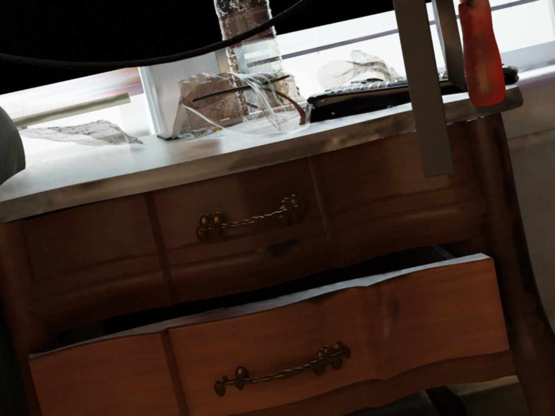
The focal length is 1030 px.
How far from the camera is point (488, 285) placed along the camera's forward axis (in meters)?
0.939

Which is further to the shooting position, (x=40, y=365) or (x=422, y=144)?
(x=40, y=365)

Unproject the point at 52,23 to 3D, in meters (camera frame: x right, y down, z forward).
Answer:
(-0.292, -0.240, 1.337)

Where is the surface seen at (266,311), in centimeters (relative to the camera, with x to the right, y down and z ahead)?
(-1.0, 9.2, 91.5)

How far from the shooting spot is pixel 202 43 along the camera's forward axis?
4.397ft

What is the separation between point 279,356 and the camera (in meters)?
0.921

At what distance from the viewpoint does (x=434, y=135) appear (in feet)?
2.395

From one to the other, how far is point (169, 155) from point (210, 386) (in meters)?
0.251

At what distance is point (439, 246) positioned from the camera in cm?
107.7

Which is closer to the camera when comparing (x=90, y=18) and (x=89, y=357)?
(x=89, y=357)

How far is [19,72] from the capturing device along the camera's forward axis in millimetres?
1352

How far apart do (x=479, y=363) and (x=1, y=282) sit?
0.455 m

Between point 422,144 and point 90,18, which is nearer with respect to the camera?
point 422,144

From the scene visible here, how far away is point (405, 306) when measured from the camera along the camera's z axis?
94.6 centimetres

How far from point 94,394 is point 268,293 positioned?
1.365 feet

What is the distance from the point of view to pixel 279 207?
941 mm

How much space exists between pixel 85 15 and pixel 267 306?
1.902 feet
